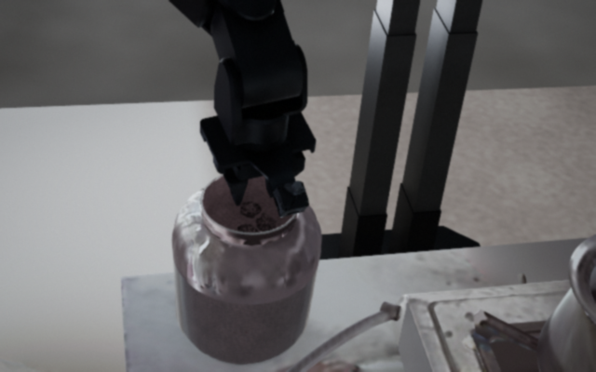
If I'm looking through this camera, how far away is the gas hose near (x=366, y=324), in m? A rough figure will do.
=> Maybe 1.0 meters.
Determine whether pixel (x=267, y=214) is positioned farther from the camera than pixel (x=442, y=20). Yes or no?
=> No.
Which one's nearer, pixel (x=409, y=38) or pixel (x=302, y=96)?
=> Pixel (x=302, y=96) is closer.
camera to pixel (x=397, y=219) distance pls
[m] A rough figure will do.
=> It's about 1.8 meters away.
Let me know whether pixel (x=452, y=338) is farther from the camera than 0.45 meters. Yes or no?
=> Yes.
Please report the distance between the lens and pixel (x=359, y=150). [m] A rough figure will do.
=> About 1.7 meters from the camera.
